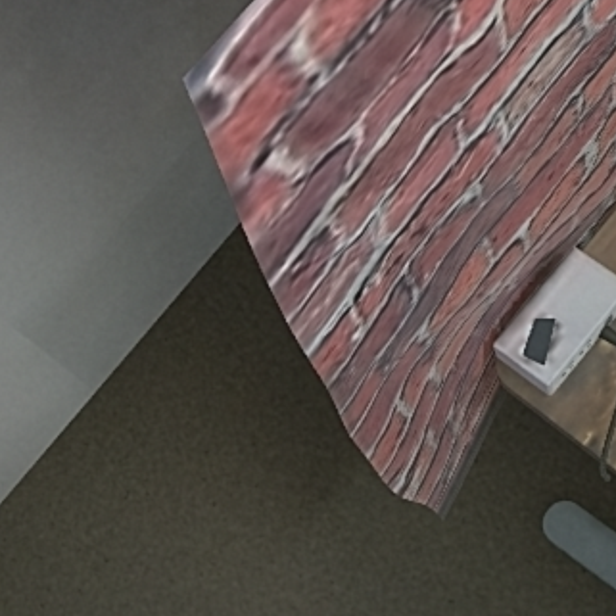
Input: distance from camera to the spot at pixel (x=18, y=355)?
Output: 2.25m
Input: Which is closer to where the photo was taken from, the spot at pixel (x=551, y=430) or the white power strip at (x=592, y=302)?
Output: the white power strip at (x=592, y=302)
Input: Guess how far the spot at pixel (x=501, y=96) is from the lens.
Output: 1.08m
